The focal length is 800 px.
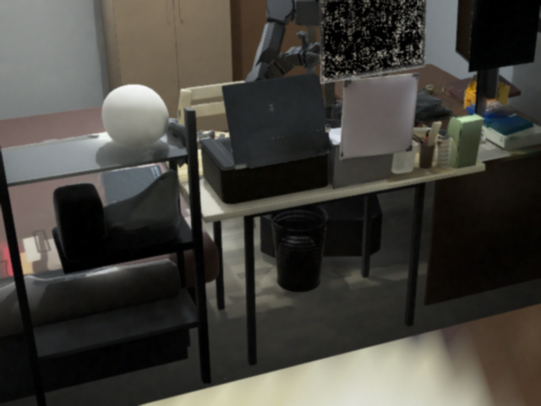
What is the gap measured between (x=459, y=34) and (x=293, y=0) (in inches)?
42.44

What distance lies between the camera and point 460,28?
4.20 metres

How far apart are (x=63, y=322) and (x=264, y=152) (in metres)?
1.02

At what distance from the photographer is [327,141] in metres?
3.03

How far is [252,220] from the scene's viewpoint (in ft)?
9.93

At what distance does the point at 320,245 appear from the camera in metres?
3.73

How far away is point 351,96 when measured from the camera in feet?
9.54

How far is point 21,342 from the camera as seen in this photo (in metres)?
3.06

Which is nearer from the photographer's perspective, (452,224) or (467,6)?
(452,224)

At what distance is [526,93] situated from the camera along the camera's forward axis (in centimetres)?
442.3

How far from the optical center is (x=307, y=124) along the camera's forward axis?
300.8cm

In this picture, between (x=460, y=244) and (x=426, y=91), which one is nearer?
(x=460, y=244)

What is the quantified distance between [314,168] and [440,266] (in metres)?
0.93

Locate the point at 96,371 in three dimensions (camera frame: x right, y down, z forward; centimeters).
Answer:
(-70.0, 67.9, 323.6)

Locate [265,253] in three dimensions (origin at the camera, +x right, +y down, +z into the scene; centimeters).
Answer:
(-2.8, 25.3, 404.6)

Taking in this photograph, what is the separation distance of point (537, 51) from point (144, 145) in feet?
8.04

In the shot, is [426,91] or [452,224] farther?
[426,91]
